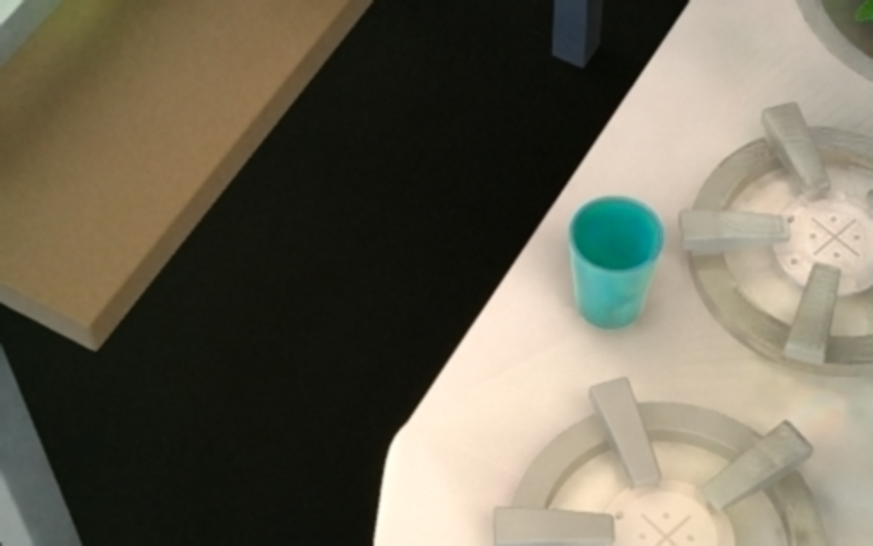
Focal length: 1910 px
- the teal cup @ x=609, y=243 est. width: 3.6 cm
